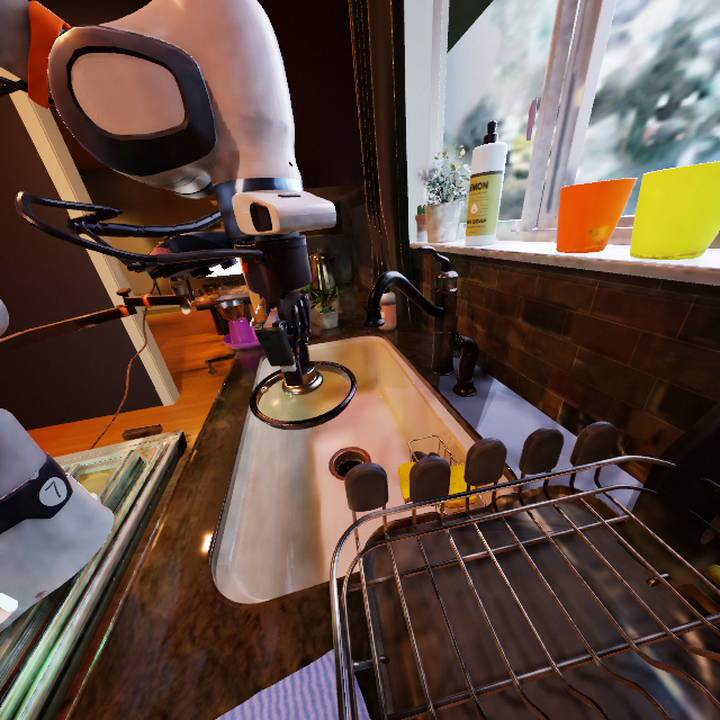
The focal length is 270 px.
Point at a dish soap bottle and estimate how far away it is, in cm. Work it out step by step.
Location: (487, 185)
Edges: (469, 192), (500, 196)
Apparent size = √((500 − 469)² + (196 − 192)²) = 31 px
Real size ≈ 6.0 cm
Depth = focal length × real size ÷ apparent size = 270 × 6.0 ÷ 31 = 52.3 cm
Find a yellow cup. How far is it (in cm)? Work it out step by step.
Location: (659, 232)
Edges: (674, 167), (674, 259)
Apparent size = 259 − 167 = 92 px
Real size ≈ 8.7 cm
Depth = focal length × real size ÷ apparent size = 270 × 8.7 ÷ 92 = 25.5 cm
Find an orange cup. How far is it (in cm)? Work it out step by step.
Location: (579, 215)
Edges: (596, 181), (596, 251)
Apparent size = 251 − 181 = 70 px
Real size ≈ 8.6 cm
Depth = focal length × real size ÷ apparent size = 270 × 8.6 ÷ 70 = 33.2 cm
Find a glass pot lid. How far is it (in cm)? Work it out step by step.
Location: (321, 392)
Edges: (251, 395), (354, 395)
Apparent size = 354 − 251 = 103 px
Real size ≈ 15.2 cm
Depth = focal length × real size ÷ apparent size = 270 × 15.2 ÷ 103 = 39.8 cm
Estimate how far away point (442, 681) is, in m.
0.210
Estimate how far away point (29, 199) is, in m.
0.175
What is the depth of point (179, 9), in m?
0.193
